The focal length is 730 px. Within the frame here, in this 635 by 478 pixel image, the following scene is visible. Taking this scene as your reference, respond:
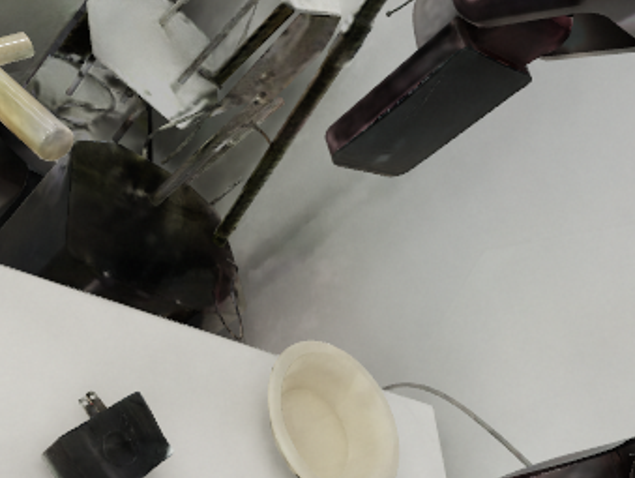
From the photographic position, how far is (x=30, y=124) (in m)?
0.170

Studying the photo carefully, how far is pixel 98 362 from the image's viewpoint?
1.827ft

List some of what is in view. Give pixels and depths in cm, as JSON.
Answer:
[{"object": "cream bowl", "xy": [338, 430], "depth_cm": 68.8}, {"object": "travel adapter", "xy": [81, 460], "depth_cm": 45.5}]

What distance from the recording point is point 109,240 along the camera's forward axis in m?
1.037

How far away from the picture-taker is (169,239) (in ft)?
3.660

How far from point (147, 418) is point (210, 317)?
618 mm

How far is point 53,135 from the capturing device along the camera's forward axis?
17.0 centimetres

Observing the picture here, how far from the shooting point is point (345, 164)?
0.152 metres

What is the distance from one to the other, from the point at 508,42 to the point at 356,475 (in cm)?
58.6

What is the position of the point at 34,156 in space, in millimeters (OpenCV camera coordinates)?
(-526, -143, 1507)

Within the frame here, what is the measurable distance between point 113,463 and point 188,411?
0.128 metres

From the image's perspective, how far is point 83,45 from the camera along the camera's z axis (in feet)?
5.625

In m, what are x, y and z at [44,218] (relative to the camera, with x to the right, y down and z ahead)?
(-0.372, -0.020, 1.085)

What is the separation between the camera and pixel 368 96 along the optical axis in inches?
5.60
